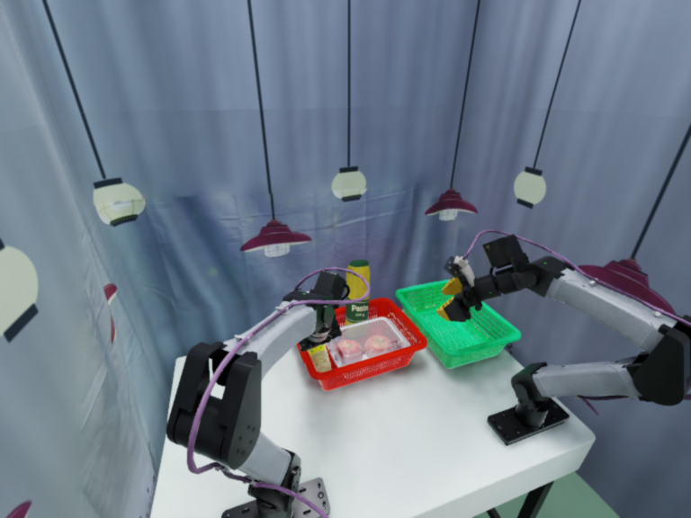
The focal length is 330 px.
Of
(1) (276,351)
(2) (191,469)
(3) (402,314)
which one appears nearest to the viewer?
(2) (191,469)

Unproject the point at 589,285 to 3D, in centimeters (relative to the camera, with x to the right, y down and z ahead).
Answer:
(45.5, 4.9, 61.2)

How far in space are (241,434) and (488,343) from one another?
765 mm

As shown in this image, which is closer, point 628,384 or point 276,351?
point 276,351

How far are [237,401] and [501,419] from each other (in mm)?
705

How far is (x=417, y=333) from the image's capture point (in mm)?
968

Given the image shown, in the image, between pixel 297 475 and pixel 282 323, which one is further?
pixel 297 475

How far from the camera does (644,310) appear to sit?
0.556m

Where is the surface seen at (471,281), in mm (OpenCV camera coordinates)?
(298, 52, 774)

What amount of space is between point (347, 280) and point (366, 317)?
0.477 ft

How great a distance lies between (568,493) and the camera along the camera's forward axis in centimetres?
135.7

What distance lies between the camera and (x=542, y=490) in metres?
0.913

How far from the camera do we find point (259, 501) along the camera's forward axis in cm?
59.3

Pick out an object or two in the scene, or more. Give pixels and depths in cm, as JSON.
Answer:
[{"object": "red plastic basket", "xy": [383, 310], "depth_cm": 112.6}, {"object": "green plastic basket", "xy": [484, 345], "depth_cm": 92.4}]

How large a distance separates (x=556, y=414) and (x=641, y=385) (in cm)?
32.0

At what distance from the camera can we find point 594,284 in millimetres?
610

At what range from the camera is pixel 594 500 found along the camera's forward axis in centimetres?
133.3

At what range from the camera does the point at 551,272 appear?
2.103 ft
